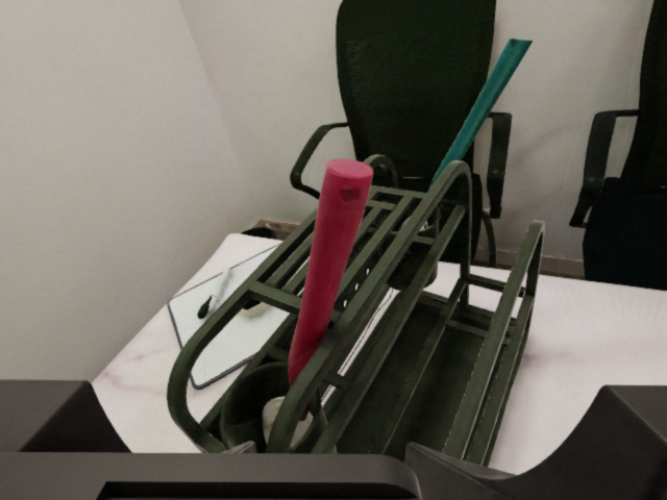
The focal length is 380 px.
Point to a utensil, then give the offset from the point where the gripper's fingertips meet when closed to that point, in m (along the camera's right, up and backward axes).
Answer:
(341, 221), offset (0.005, 0.092, -0.041)

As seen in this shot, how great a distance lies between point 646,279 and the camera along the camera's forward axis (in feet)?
2.744

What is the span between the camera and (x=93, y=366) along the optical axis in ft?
4.563

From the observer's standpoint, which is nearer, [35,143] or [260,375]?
[260,375]

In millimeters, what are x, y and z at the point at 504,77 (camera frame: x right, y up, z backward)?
(162, 163, -356)

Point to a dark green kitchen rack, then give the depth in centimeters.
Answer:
[452,353], 48.7 centimeters

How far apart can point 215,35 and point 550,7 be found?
1.186 meters

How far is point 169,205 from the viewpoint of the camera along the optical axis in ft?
5.190

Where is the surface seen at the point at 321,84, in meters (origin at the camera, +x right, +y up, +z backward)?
(-0.046, 0.629, -1.439)

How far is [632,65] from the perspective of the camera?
39.38 inches

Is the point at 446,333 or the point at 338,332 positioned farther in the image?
the point at 446,333

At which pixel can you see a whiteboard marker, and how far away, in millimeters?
[201,314], 621 millimeters

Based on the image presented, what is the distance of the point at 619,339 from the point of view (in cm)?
46.8

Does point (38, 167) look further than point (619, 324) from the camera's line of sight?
Yes

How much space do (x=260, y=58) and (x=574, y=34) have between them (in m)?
1.063

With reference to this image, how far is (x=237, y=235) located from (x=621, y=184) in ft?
3.646

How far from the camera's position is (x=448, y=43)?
106.2 centimetres

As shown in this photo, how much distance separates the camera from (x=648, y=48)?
0.858 m

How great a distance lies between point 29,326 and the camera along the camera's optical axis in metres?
1.191

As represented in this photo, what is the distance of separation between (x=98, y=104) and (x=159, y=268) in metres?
0.649
